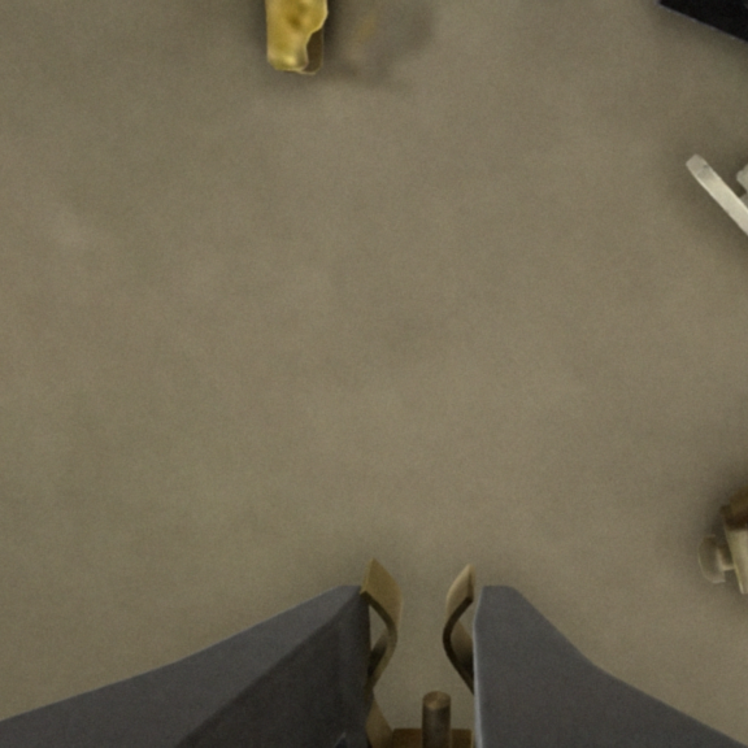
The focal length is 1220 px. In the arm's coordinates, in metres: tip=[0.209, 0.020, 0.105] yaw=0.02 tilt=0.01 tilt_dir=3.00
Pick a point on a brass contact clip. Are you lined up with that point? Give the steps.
Brass contact clip: pixel (744, 500)
Spot straight below the gripper: (445, 530)
Gap right in the image ≈ 0.032 m
Gap up in the image ≈ 0.005 m
Image right, in the arm's axes = (cos(yaw), sin(yaw)) = (cos(0.02), sin(0.02)) = (1.000, 0.020)
Image up, in the arm's axes = (-sin(yaw), cos(yaw)) = (-0.020, 1.000)
Move = gap right × image right + gap up × image up = 0.032 × (1.000, 0.020) + 0.005 × (-0.020, 1.000) = (0.032, 0.006) m
Goal = tip + move = (0.209, 0.020) + (0.032, 0.006) = (0.241, 0.026) m
Distance to move = √(0.032² + 0.006²) = 0.033 m
Lined up (within 0.02 m)? 0.033 ≥ 0.02, so no
